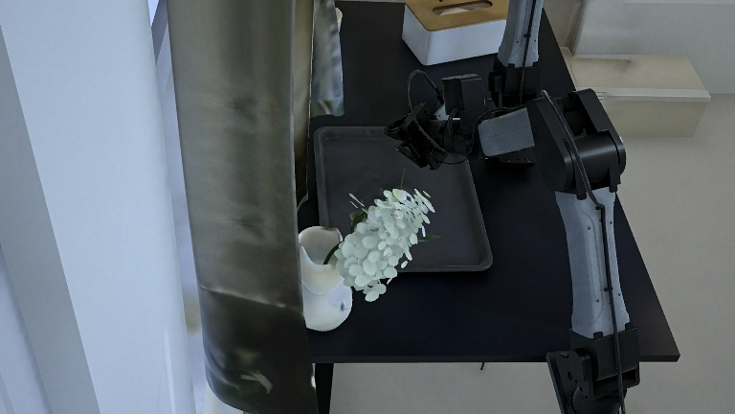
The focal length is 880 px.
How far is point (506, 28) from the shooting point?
1571 millimetres

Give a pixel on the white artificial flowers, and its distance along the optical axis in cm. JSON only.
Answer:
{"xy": [364, 267], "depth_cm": 111.9}

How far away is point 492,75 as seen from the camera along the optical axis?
160.3 centimetres

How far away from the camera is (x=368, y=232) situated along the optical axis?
113.1cm

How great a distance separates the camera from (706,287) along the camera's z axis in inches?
96.20

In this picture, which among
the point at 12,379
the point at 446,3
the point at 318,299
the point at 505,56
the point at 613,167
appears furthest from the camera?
the point at 446,3

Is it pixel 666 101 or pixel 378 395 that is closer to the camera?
pixel 378 395

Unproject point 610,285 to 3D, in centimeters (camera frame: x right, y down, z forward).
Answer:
(31.3, 10.1, 113.0)

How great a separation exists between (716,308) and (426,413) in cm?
89.7

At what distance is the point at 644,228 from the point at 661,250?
9.2 centimetres

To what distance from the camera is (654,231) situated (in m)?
2.590

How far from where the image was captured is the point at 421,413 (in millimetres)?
2081

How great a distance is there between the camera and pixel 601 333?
1.138 m

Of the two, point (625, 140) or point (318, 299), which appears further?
point (625, 140)

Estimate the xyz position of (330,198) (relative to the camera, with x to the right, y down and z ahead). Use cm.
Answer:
(-6.5, -1.4, 153.5)

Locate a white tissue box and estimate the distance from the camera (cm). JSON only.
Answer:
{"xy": [490, 37], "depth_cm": 186.7}

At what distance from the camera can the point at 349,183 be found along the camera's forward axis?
1568mm

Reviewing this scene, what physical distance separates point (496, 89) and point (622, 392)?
0.639 metres

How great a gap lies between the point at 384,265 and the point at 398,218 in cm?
7.0
